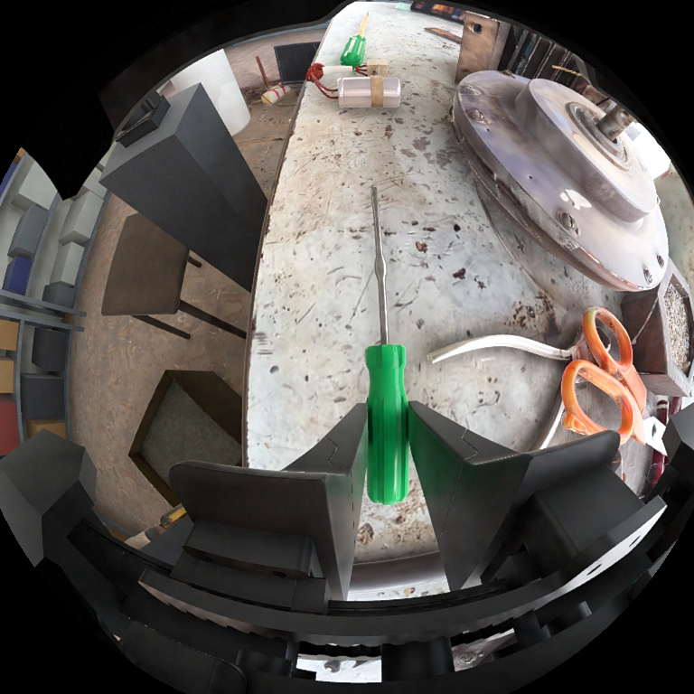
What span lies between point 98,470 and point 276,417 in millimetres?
1930

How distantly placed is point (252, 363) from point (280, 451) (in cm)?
5.2

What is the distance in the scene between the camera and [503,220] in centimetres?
14.1

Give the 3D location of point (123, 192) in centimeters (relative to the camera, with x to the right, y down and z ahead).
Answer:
(-31.0, -21.5, 22.6)

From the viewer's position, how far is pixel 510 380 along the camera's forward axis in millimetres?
131

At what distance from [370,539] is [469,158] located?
225mm

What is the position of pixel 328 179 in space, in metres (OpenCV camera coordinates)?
(-0.012, -0.112, 0.151)

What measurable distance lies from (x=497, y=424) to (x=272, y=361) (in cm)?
13.2

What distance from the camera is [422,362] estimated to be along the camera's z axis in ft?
0.45

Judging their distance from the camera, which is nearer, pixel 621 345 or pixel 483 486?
pixel 483 486

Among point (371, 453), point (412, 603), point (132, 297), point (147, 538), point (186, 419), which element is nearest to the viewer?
point (412, 603)

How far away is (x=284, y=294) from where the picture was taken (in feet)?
0.47

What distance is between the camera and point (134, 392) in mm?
1037

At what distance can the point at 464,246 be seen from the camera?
0.461 ft

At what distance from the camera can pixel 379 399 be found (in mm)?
99

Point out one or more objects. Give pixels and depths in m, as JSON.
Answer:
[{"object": "small green handled screwdriver", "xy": [384, 489], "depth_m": 0.093}, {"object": "electrical component", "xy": [388, 92], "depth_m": 0.134}, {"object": "curved white rod", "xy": [538, 348], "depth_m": 0.121}, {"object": "orange handled scissors", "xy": [627, 394], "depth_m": 0.097}, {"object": "stepped metal motor disc", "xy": [568, 199], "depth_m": 0.083}, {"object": "stool", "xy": [141, 293], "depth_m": 0.530}]

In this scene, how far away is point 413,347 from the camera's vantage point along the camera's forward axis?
13.7cm

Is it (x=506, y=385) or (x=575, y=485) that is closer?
(x=575, y=485)
